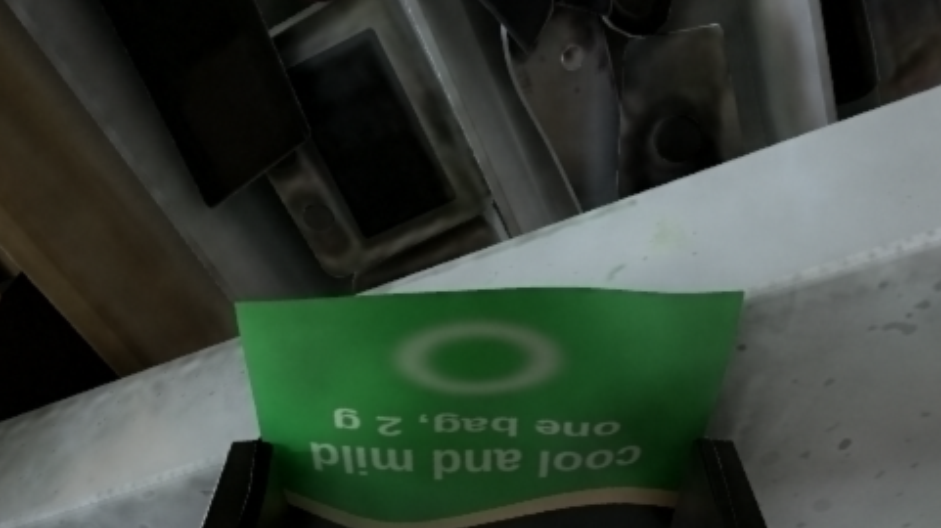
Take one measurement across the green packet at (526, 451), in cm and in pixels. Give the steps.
Real span ≈ 6.2 cm
Edge pixels: (274, 451), (690, 451)
Span in the image = 690 - 274 = 416 px
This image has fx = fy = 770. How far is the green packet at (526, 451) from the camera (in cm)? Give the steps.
Distance = focal length * real span / span in the image = 770 * 6.2 / 416 = 11.5 cm
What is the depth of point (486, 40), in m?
0.236
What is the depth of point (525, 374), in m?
0.104
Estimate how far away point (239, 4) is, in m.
0.203
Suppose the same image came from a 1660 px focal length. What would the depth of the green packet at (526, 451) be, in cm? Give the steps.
Distance = focal length * real span / span in the image = 1660 * 6.2 / 416 = 24.7 cm
